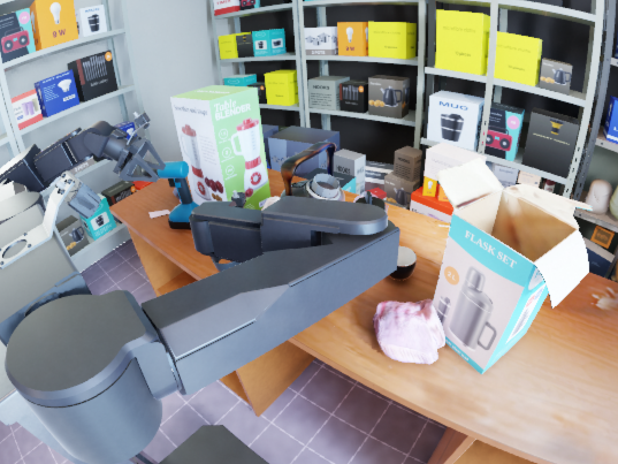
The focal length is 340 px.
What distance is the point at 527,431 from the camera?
1.400 feet

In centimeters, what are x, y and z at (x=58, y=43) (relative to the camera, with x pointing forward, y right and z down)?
(142.2, -152.1, -112.2)

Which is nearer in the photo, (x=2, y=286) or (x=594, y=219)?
(x=2, y=286)

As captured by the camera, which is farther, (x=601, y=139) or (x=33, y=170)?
(x=601, y=139)

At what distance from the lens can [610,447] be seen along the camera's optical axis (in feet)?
1.127

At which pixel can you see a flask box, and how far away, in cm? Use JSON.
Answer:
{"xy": [524, 234], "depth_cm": 54.4}

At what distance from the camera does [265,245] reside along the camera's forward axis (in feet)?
1.540

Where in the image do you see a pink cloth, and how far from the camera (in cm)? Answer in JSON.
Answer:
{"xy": [417, 326], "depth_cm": 59.6}

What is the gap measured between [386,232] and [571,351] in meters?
0.532

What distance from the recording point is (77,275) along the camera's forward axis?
0.272 meters

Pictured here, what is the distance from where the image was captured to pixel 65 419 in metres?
0.172

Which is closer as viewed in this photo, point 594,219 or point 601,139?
point 601,139

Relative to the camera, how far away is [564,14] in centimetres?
99.1

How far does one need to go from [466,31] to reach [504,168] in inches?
29.42

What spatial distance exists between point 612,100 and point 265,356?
1.993 m

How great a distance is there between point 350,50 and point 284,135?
766 mm

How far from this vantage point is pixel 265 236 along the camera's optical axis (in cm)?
46.3

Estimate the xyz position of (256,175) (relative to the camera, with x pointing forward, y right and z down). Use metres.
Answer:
(1.020, -0.162, -0.172)

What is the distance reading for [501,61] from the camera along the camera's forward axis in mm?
1327
